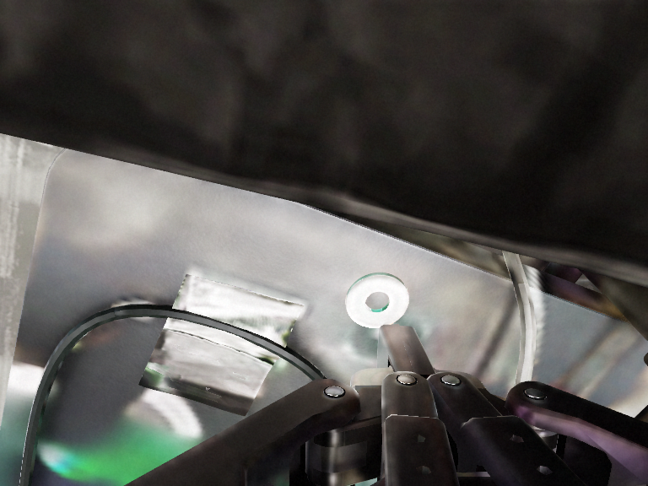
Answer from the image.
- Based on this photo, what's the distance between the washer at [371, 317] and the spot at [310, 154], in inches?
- It's about 4.4 inches.
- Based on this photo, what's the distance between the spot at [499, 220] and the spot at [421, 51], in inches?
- It's about 1.0 inches.
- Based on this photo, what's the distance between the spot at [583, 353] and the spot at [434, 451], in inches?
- It's about 4.7 inches.
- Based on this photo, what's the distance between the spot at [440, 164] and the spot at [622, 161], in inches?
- It's about 0.9 inches.
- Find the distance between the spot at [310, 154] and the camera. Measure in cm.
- 6.3 centimetres.
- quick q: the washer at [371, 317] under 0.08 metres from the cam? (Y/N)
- N
